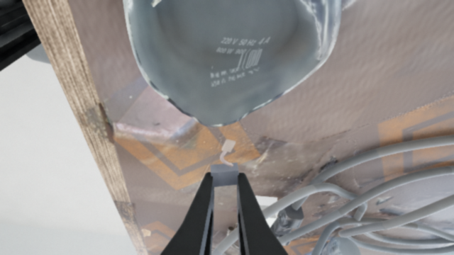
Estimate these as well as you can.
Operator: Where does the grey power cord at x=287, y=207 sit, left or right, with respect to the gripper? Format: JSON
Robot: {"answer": "right"}
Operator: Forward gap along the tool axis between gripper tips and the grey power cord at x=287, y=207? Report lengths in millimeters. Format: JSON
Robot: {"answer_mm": 77}
